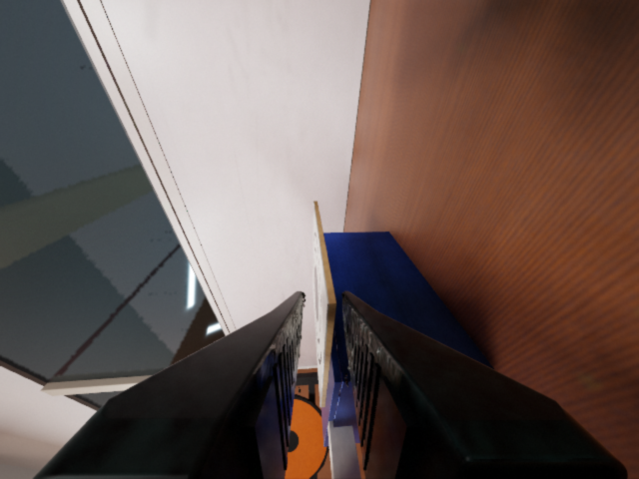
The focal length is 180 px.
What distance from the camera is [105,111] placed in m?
0.314

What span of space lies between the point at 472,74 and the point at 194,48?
1.189 feet

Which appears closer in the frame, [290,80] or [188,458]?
[188,458]

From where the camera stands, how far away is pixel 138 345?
71.2cm

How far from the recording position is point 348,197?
1.320 ft

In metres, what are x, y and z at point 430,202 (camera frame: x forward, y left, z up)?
(0.142, -0.086, 0.029)

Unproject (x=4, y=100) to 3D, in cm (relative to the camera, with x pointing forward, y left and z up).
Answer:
(29.6, 50.6, 22.4)

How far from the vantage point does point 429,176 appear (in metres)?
0.143

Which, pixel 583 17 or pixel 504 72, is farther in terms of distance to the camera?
pixel 504 72

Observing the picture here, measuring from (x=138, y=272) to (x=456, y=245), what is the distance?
0.717 metres

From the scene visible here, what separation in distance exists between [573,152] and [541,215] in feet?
0.077

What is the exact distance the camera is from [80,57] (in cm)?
27.6

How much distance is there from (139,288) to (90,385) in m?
0.744

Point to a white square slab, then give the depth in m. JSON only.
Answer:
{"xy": [323, 367], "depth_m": 0.107}

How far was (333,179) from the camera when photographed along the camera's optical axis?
15.27 inches

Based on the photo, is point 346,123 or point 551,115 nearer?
point 551,115

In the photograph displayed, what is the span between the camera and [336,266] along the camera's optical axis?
159 millimetres

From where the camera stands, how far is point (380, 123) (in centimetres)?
23.0
